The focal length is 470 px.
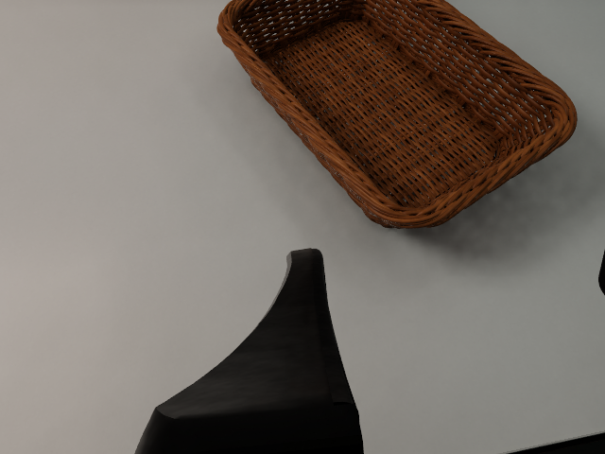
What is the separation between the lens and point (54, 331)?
0.376m

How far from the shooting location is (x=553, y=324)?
0.371 metres

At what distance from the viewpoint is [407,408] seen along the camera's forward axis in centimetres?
34.5

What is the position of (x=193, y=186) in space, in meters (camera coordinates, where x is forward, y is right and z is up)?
(0.440, -0.103, 0.038)

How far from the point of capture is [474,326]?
0.372 metres

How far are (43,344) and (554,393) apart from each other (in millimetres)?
390

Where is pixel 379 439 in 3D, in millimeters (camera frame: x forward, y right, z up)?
(335, 54, -149)

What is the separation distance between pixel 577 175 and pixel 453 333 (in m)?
0.194

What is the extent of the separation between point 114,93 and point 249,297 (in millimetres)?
279

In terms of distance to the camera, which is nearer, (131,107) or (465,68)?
(465,68)

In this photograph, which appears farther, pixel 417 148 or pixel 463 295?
pixel 417 148

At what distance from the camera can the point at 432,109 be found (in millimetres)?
464

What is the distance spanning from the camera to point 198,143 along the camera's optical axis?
46.4 cm

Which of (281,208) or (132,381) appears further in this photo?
(281,208)

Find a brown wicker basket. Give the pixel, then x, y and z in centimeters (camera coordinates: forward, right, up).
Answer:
(475, 189), at (34.7, 12.4, 2.7)

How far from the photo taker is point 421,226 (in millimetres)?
339

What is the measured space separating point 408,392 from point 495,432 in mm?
63

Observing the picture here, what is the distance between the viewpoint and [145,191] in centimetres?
43.9
